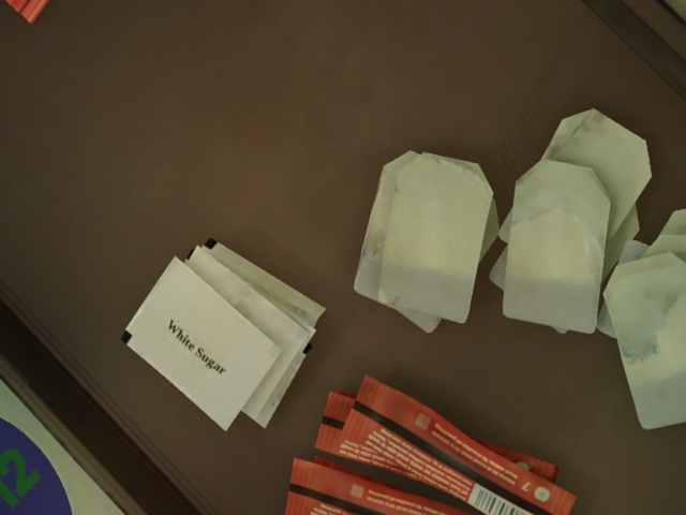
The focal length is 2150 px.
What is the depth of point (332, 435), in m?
0.849
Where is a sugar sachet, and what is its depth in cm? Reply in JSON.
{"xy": [227, 369], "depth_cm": 83.5}
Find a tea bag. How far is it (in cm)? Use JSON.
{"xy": [434, 240], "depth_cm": 81.0}
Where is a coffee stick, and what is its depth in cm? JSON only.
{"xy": [432, 452], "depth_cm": 82.3}
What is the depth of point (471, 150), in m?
0.816
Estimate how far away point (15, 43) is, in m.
0.892
